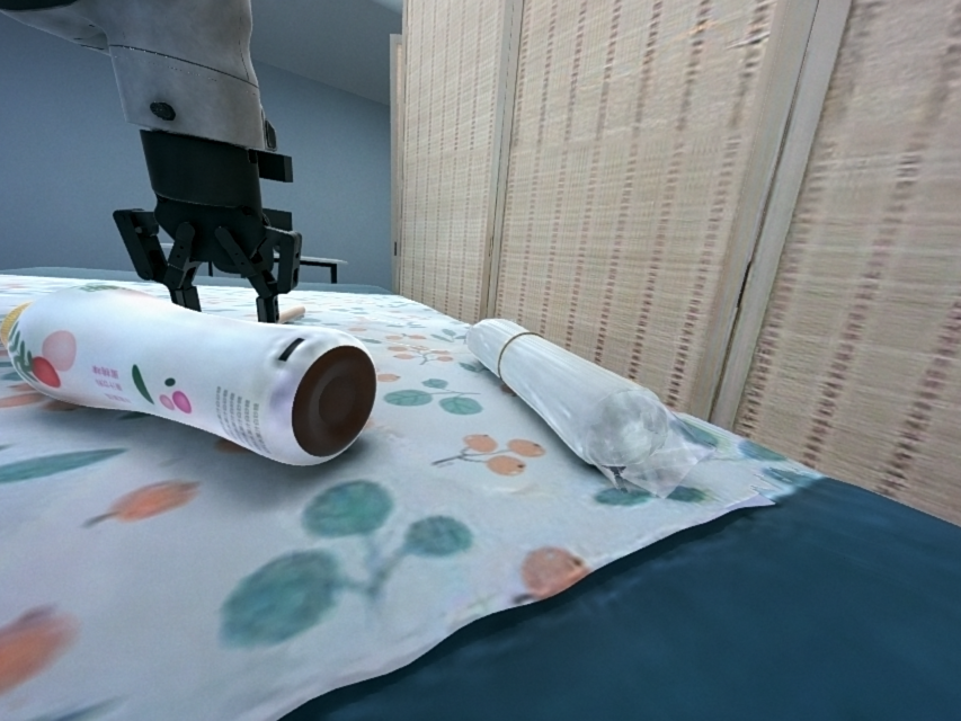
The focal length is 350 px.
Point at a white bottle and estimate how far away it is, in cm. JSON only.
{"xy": [79, 362], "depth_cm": 17.0}
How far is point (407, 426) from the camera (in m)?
0.220
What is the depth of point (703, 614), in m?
0.116
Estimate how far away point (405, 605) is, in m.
0.105
